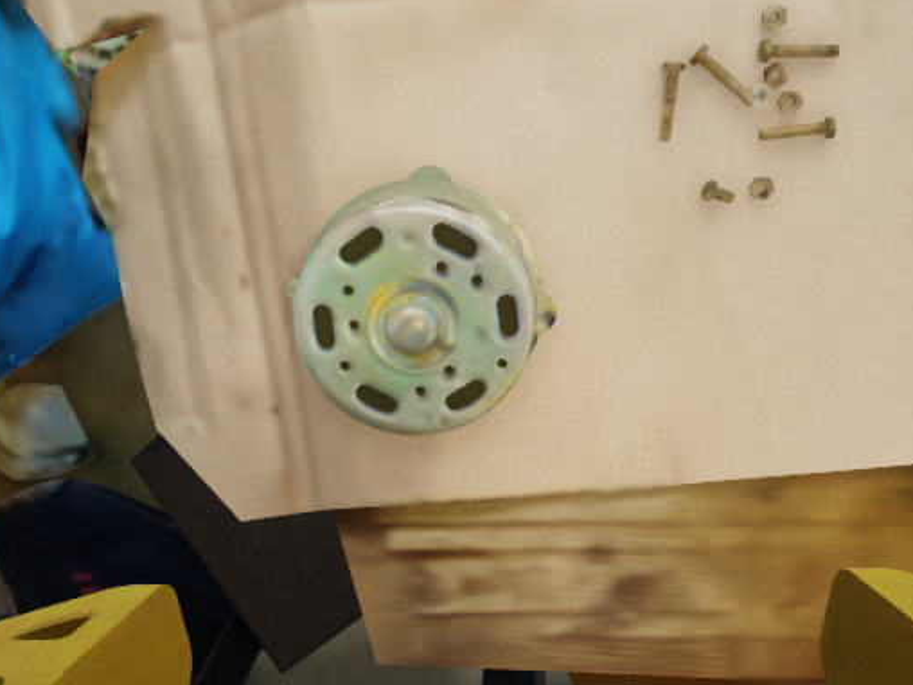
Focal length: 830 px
Q1. How wide must the gripper open to fit around the motor housing at <387, 299> (cm)? Answer in JSON.
A1. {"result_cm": 7.5}

Q2. the depth at the motor housing at <387, 299> (cm)? Answer in JSON.
A2. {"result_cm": 25.4}

